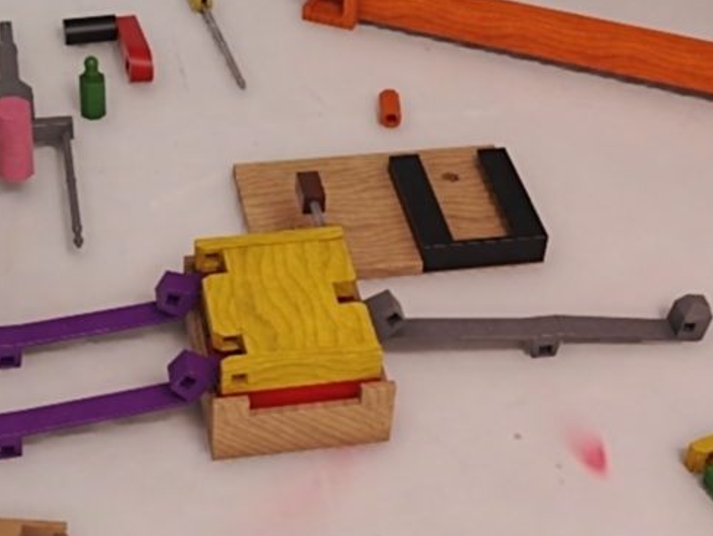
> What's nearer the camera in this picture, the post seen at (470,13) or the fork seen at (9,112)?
the fork
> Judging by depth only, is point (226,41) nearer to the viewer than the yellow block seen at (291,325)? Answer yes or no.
no
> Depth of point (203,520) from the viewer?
620mm
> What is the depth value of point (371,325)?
645mm
